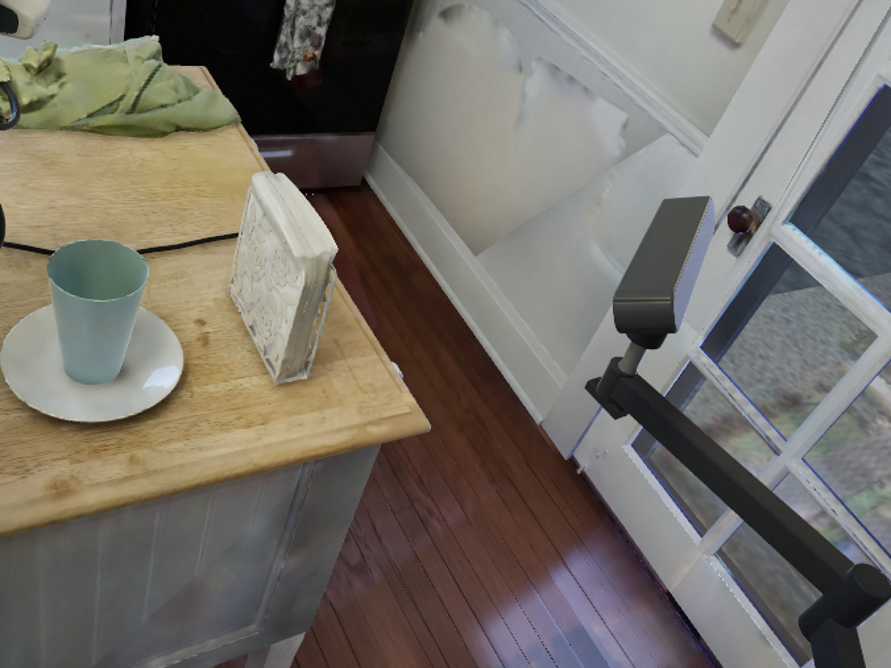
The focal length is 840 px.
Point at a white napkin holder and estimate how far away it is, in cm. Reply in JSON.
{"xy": [287, 298], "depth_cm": 85.4}
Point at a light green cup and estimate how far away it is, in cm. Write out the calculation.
Pixel: (90, 332)
Endpoints: (92, 238), (115, 376)
Span in the image = sqrt((115 - 92)^2 + (376 - 238)^2) = 140 px
Actual span ≈ 14.1 cm
Distance from the camera = focal length * actual span / span in the image = 840 * 14.1 / 140 = 84.6 cm
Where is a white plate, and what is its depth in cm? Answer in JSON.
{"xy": [129, 391], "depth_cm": 84.3}
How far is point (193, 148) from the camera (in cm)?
121.0
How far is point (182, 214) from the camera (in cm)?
108.8
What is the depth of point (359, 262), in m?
2.626
